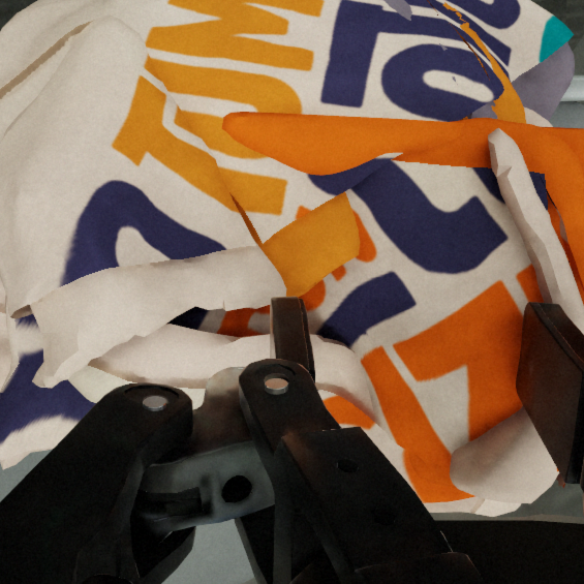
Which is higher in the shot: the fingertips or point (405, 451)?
The fingertips.
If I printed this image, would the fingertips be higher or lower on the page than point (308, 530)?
Higher.
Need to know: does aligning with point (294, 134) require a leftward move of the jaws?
Yes.
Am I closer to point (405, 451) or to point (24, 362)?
Point (405, 451).
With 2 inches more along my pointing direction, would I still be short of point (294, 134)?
No.
